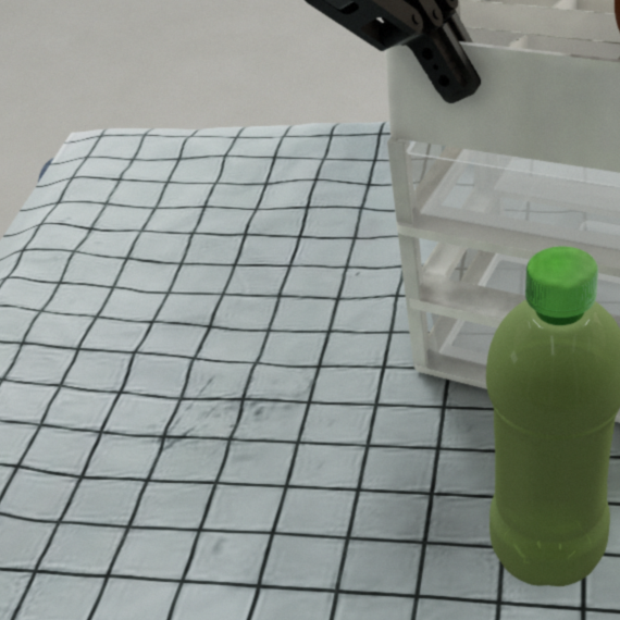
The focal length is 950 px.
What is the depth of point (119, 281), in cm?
77.8
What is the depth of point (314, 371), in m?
0.690
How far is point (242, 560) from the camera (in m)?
0.577
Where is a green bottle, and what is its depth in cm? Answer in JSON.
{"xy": [566, 448], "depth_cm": 45.5}
